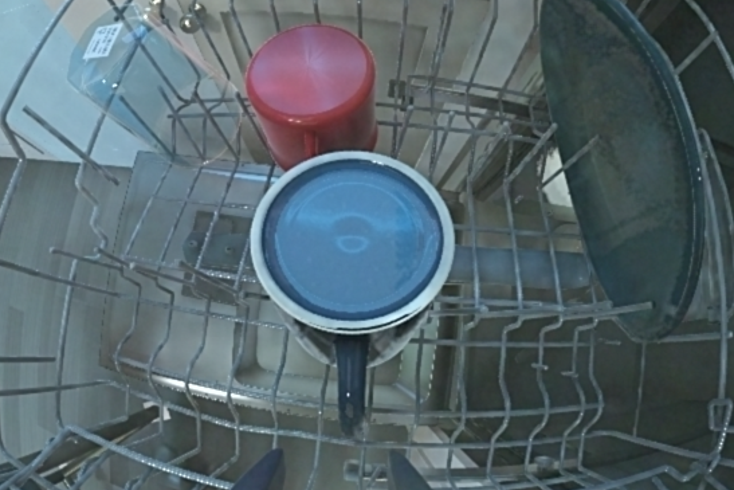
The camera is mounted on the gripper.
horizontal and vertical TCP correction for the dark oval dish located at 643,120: Right 141 millimeters, then up 123 millimeters.
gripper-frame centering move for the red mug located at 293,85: Left 28 millimeters, then up 140 millimeters.
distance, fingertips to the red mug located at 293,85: 187 millimeters.
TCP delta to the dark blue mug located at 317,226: Left 9 millimeters, then up 71 millimeters, then forward 63 millimeters.
